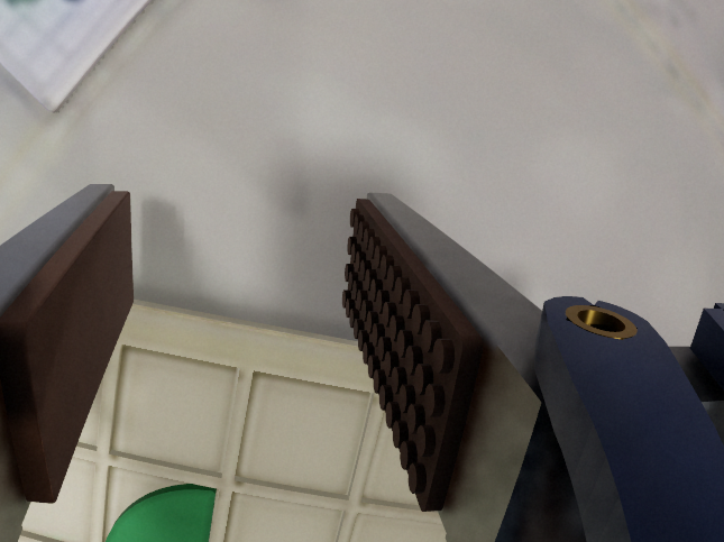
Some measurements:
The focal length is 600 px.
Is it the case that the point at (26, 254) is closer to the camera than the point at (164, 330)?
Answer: Yes
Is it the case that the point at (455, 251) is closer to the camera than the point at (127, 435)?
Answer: Yes
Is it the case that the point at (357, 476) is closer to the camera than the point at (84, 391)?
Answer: No
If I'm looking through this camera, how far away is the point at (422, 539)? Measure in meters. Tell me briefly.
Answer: The camera is 0.138m from the point at (422, 539).
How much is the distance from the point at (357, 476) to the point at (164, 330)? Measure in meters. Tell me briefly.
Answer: 0.054m
